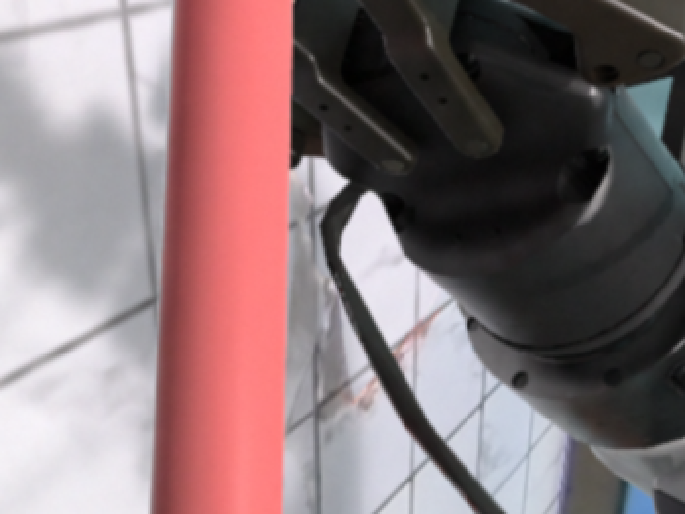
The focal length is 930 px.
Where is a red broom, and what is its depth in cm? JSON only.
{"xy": [235, 487], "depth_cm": 16.2}
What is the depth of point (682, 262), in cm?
26.1
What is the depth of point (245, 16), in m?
0.18
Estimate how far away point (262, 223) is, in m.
0.17
